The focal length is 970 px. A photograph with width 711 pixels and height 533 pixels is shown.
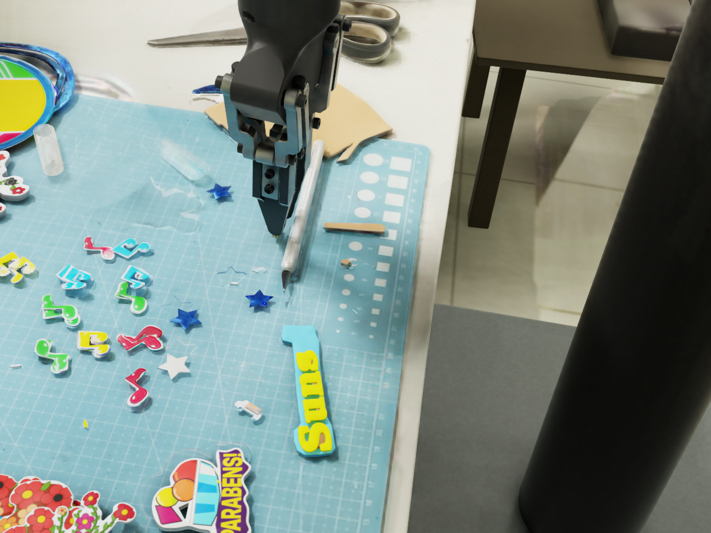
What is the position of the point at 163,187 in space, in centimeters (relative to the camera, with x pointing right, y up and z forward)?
(-11.6, 4.7, 58.4)

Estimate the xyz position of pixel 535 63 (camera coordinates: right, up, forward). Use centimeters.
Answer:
(26.7, 30.2, 143.9)

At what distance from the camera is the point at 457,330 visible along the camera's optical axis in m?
1.20

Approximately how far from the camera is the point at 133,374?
472 mm

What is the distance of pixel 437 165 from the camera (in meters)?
0.63

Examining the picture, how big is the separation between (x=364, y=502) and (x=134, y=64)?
388 mm

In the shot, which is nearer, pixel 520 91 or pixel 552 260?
pixel 520 91

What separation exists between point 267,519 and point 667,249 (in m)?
0.41

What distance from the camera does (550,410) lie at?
920 mm

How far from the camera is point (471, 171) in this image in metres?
1.87

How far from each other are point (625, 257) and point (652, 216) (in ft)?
0.17

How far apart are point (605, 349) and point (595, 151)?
1.22 m

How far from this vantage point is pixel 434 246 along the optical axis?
570 millimetres

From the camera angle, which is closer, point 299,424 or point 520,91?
point 299,424

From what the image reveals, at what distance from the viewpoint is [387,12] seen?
74.9 cm

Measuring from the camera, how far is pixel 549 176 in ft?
6.16
